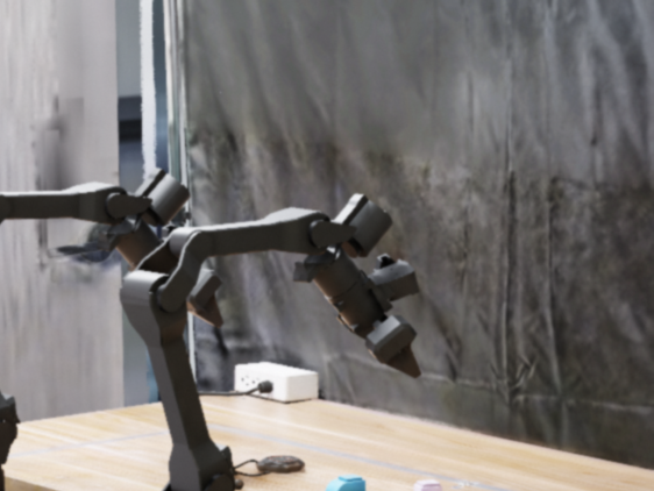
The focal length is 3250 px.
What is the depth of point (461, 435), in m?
5.023
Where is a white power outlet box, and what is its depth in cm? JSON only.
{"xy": [305, 386], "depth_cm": 533.0}
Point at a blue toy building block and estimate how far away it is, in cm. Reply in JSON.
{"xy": [346, 489], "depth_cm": 459.6}
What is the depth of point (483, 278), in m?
5.004
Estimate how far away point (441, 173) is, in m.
5.082
